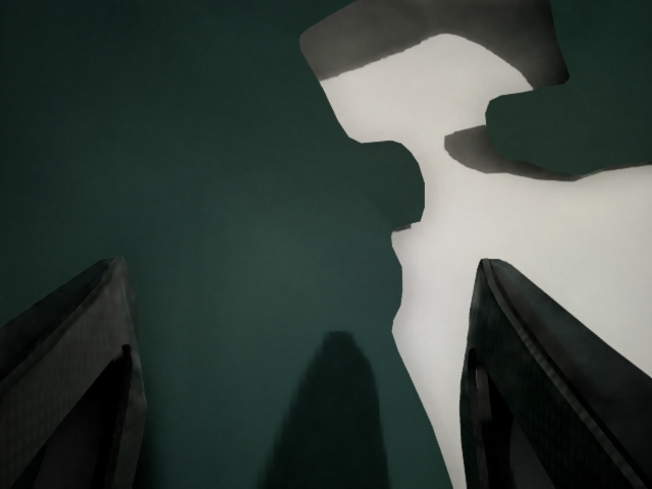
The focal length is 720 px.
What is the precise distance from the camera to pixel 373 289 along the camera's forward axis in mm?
147

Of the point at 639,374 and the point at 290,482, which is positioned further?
the point at 290,482

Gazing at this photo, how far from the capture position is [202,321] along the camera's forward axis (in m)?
0.133

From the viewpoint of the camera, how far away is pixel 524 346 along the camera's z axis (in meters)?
0.071

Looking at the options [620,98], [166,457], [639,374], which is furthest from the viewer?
[620,98]

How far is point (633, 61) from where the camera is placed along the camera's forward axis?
165 mm

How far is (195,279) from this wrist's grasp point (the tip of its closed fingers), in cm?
4.3

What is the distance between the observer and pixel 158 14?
13.5 centimetres

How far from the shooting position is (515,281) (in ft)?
0.291

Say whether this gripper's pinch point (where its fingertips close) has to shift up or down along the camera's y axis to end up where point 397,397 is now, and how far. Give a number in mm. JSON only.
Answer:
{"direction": "down", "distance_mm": 22}

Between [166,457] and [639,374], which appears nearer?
[639,374]

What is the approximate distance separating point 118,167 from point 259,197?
28 mm

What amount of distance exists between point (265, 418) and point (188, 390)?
0.014 metres

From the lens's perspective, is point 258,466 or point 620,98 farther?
point 620,98

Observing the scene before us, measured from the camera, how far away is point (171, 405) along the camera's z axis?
0.126 meters

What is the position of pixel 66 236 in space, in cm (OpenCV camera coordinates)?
(-5.1, -0.1, 14.0)

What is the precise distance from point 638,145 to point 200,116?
9.8 centimetres

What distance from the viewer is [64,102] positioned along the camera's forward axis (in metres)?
0.142

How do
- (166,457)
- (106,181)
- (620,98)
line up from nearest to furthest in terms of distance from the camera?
(166,457)
(106,181)
(620,98)

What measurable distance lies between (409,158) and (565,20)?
51mm

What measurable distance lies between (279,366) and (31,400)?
0.236 feet

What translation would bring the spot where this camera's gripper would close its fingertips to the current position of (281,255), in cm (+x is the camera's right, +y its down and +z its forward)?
(-0.5, -0.5, 4.4)

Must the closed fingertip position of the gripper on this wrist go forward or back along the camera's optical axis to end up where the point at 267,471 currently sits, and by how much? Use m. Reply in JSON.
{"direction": "forward", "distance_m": 0.025}

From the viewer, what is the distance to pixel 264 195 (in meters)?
0.144

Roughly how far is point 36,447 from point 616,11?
6.05 inches

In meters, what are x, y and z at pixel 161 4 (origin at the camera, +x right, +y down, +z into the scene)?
(-0.031, -0.045, 0.134)

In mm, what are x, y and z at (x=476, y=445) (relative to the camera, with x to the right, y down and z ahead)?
(18, 25, 88)
